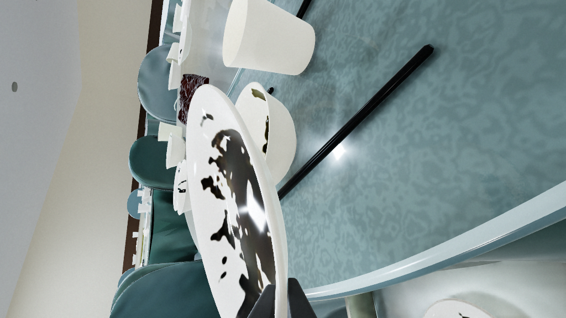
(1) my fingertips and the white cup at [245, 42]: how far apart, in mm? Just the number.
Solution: 191
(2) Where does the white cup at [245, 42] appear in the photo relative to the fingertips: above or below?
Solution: above
